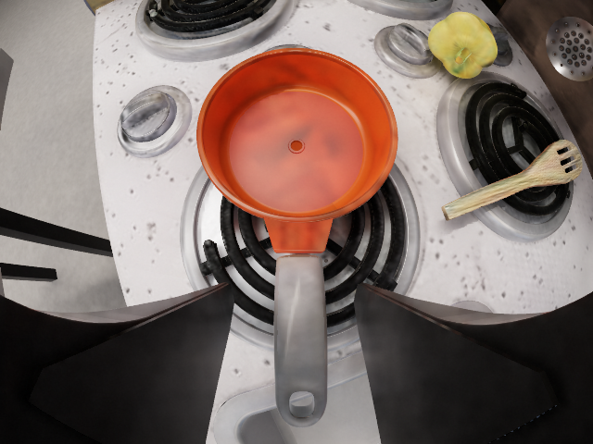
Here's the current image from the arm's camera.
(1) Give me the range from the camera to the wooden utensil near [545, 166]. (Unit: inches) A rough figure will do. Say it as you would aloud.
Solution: six inches
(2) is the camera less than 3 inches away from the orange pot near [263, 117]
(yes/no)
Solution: no
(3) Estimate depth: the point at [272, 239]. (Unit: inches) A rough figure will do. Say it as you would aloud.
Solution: four inches
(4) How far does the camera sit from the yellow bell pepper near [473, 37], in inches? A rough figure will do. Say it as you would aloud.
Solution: six inches
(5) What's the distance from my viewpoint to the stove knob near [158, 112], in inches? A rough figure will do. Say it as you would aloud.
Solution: six inches
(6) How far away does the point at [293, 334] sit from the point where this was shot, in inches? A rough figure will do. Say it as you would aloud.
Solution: four inches
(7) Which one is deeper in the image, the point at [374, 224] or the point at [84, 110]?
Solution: the point at [84, 110]
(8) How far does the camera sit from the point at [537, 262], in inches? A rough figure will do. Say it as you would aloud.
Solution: six inches
